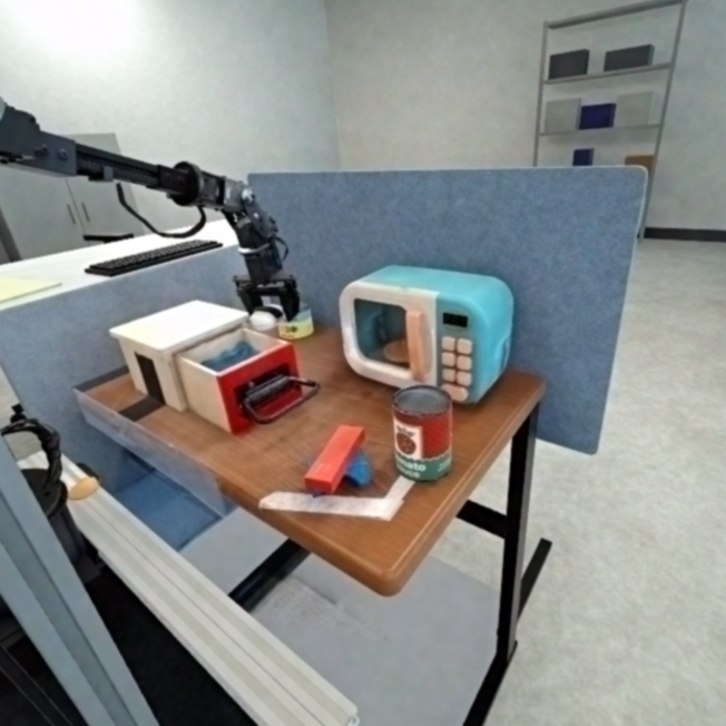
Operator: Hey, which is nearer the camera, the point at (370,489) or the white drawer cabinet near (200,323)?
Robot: The point at (370,489).
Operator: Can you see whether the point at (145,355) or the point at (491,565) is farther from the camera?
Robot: The point at (491,565).
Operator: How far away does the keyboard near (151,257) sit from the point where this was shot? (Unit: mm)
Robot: 1226 millimeters.
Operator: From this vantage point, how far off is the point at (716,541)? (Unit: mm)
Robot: 1101 millimeters.
